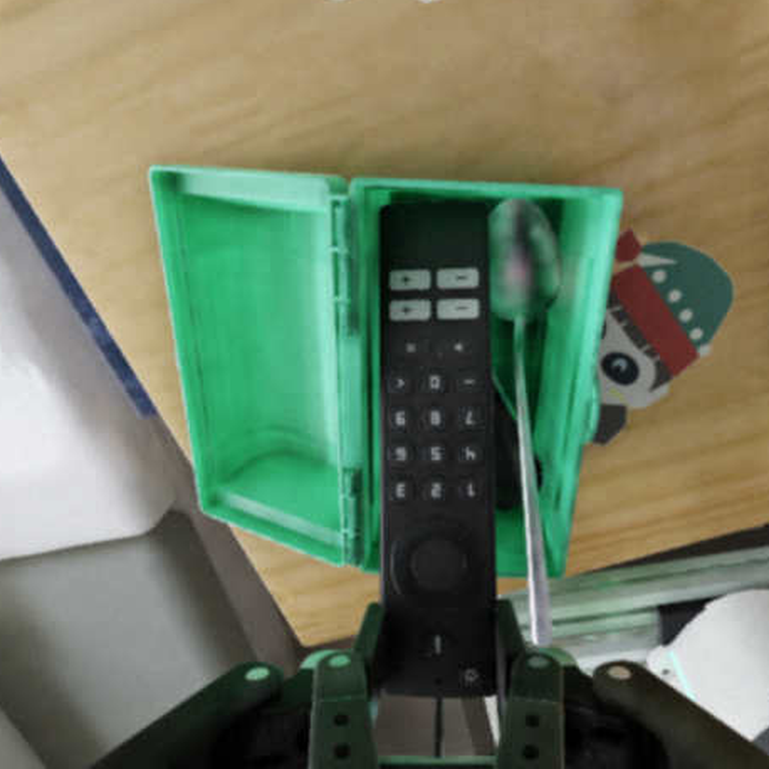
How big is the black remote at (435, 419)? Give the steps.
Actual span ≈ 15.7 cm
Endpoints: (433, 200), (439, 698)
Apparent span = √((439 - 433)² + (698 - 200)²) = 498 px
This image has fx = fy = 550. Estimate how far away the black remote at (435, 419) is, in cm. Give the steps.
Distance from the camera = focal length · actual span / apparent span = 550 · 15.7 / 498 = 17.3 cm
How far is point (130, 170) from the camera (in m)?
0.207
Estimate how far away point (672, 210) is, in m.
0.212
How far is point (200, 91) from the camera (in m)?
0.197
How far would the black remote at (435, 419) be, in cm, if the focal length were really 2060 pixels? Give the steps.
Distance from the camera = focal length · actual span / apparent span = 2060 · 15.7 / 498 = 64.9 cm
